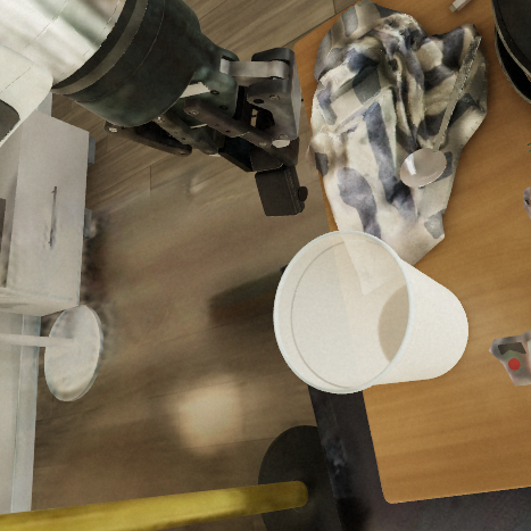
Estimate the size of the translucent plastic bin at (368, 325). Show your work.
True size ≈ 14.7 cm
Edge pixels: (285, 268), (433, 378)
Size in pixels = √((433 − 285)² + (378 − 268)²) = 184 px
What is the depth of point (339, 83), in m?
0.624
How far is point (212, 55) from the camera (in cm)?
30.3
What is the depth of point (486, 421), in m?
0.470
